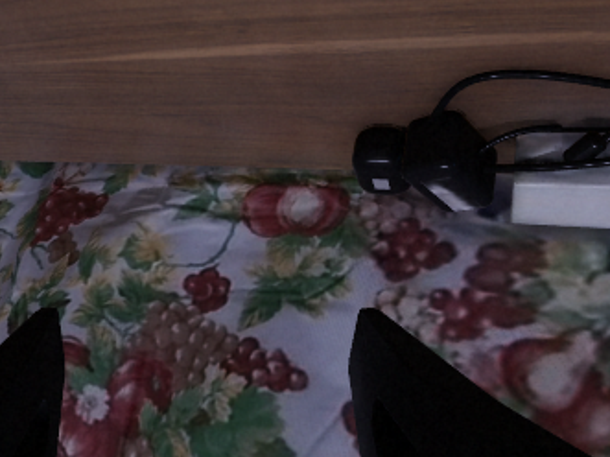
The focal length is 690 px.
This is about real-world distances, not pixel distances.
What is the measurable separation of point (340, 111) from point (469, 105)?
94 mm

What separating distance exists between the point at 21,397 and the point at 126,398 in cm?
54.1

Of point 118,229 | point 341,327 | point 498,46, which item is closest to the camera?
point 498,46

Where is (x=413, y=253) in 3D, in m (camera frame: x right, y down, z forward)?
(0.087, 0.021, 0.582)

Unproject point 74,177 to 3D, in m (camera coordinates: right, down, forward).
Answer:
(-0.249, -0.055, 0.716)

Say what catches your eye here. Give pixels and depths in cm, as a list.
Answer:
- black power adapter (457,175): 50.9 cm

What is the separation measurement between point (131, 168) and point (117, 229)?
0.080 meters

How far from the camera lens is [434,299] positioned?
557 millimetres

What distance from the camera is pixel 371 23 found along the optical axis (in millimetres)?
447

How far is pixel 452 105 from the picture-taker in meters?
0.518

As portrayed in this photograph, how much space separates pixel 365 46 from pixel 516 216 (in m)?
0.188

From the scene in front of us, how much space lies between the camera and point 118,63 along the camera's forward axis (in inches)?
20.75

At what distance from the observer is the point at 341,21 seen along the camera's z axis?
0.449 metres

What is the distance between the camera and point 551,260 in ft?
1.845

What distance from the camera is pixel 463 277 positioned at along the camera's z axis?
0.562 m

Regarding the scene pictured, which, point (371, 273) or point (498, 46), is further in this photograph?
point (371, 273)

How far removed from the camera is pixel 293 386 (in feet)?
1.818
